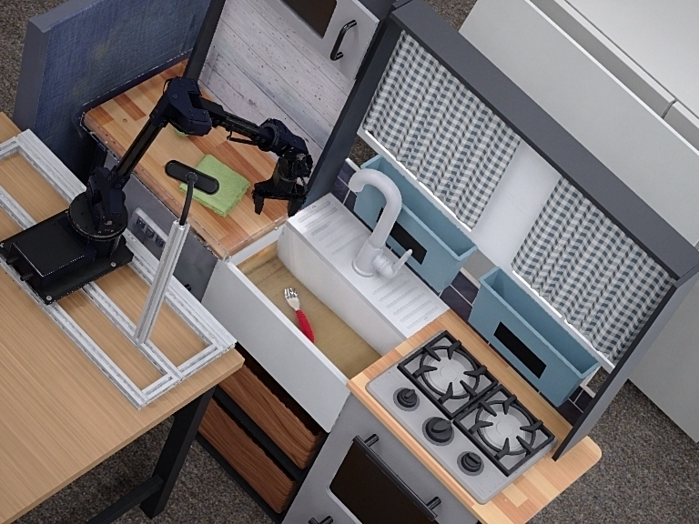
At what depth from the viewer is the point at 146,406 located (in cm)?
324.8

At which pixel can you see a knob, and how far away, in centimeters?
[443,435], 334.5 centimeters

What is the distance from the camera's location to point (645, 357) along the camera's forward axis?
4.152m

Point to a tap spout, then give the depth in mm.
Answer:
(396, 198), 3395 mm

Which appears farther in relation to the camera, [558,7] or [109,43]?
[558,7]

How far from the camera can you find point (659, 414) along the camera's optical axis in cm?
424.5

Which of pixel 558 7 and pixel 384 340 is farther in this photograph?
pixel 558 7

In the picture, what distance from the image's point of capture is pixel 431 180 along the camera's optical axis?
11.190 ft

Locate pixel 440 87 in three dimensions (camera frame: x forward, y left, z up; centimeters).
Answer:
(328.5, -15.3, 29.5)

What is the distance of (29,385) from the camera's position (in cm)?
320.6

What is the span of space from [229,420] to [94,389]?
556 mm

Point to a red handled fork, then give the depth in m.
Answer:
[304, 329], 3.541 m

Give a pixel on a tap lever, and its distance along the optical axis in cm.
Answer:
(390,266), 349.5 cm

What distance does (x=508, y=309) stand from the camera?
335.7 centimetres

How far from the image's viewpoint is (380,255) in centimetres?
350.6

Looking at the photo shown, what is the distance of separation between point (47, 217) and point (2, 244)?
5.30 inches

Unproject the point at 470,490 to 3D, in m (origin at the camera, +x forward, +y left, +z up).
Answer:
(3.311, -0.206, -0.390)

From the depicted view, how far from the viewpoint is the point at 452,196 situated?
133.16 inches

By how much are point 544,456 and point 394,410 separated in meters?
0.282

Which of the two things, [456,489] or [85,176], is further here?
[85,176]

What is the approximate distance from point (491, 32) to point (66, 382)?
49.10 inches
